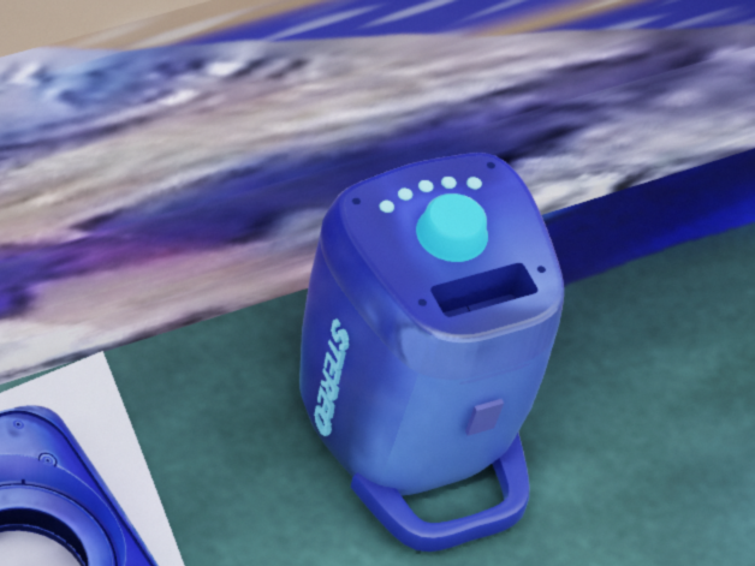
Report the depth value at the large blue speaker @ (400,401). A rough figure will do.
2.3 m
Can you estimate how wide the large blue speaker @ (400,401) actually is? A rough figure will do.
0.2 m
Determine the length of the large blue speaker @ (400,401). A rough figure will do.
0.3 m
